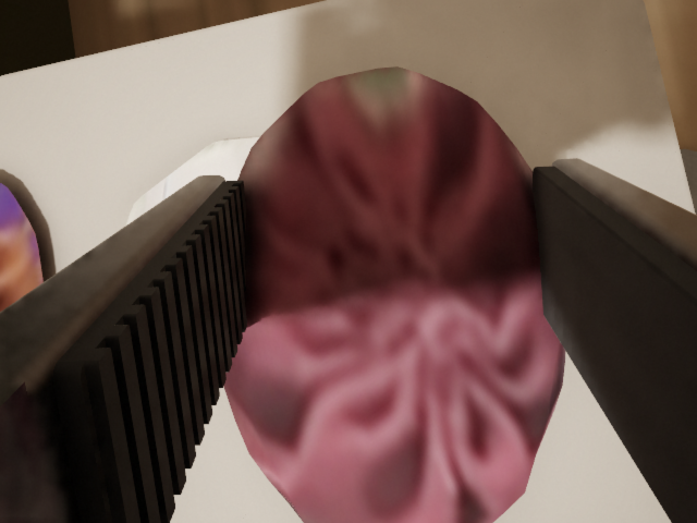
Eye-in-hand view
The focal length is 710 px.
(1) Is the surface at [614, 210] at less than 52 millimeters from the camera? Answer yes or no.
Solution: no
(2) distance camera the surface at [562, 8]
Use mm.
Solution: 183 millimeters
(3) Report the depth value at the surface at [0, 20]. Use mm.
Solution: 723 millimeters
